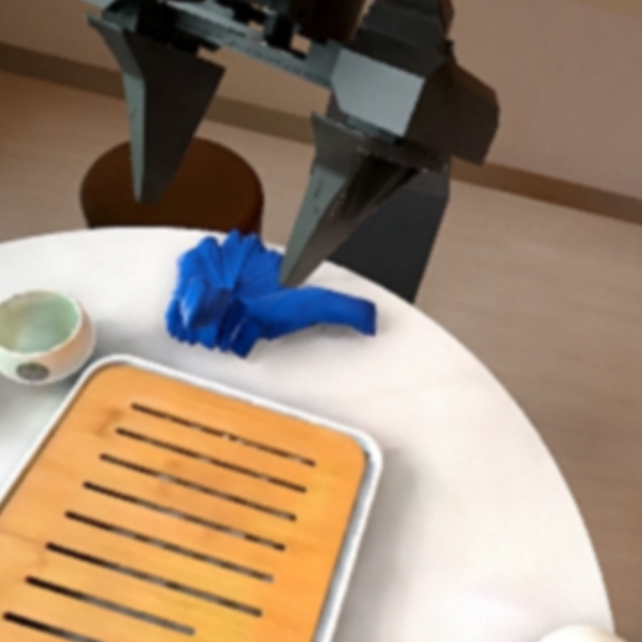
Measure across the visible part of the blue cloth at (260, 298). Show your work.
Actual size ~ 15.7 cm
Edges: (176, 280), (375, 324)
Apparent size = sqrt((375 - 176)**2 + (324 - 280)**2) = 204 px
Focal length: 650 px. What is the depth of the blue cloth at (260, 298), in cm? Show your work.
Depth = focal length * actual size / apparent size = 650 * 15.7 / 204 = 50.0 cm
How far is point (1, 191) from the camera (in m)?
1.52
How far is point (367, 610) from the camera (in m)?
0.40
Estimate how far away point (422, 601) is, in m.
0.41
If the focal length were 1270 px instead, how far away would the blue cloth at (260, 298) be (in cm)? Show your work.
Depth = focal length * actual size / apparent size = 1270 * 15.7 / 204 = 97.7 cm
